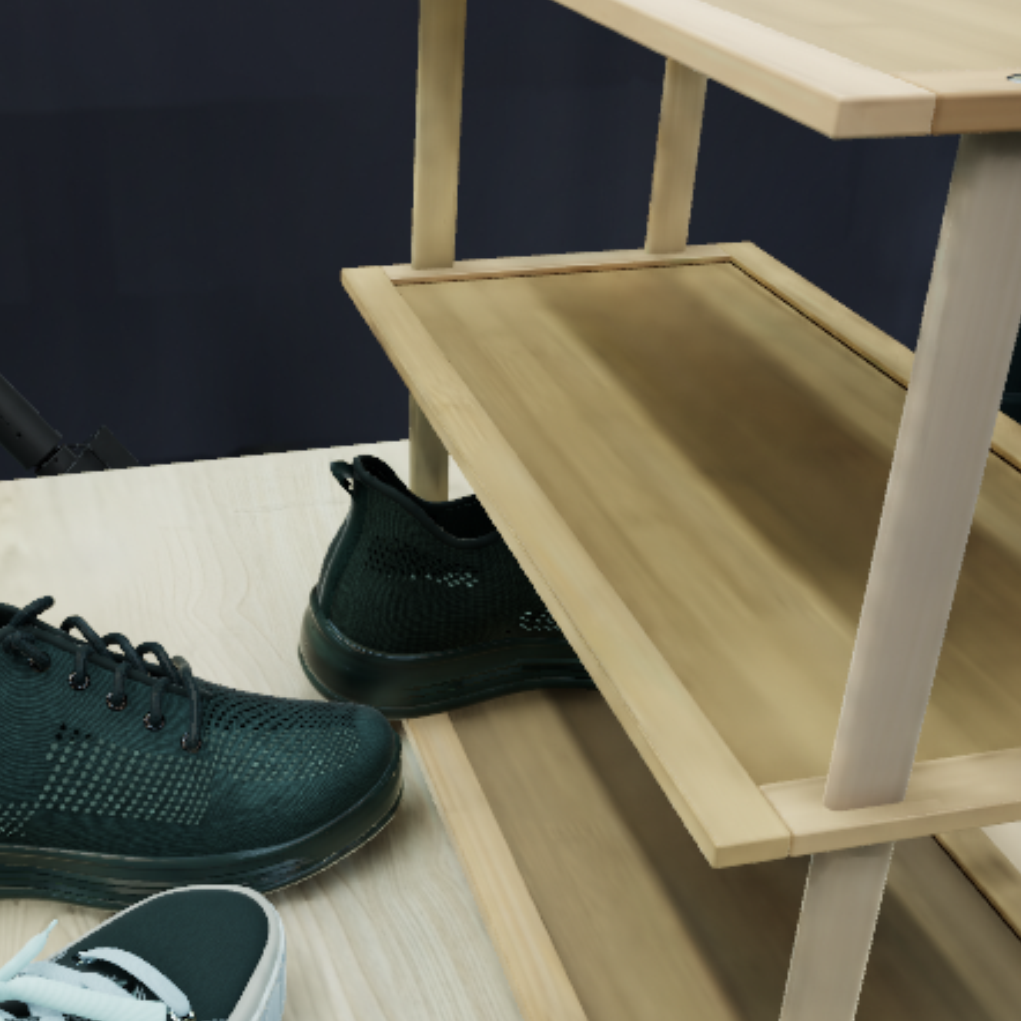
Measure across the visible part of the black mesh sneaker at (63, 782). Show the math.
Physical span ≈ 11.1 cm
Endpoints: (63, 630), (63, 902)
Span in the image = 902 − 630 = 272 px
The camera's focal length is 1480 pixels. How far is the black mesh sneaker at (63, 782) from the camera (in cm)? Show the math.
Depth = focal length × physical span ÷ span in the image = 1480 × 11.1 ÷ 272 = 60.4 cm
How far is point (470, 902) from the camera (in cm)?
60.9
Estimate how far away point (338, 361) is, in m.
2.179
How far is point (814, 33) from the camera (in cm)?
35.1
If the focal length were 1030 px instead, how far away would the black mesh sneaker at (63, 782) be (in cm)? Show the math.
Depth = focal length × physical span ÷ span in the image = 1030 × 11.1 ÷ 272 = 42.0 cm
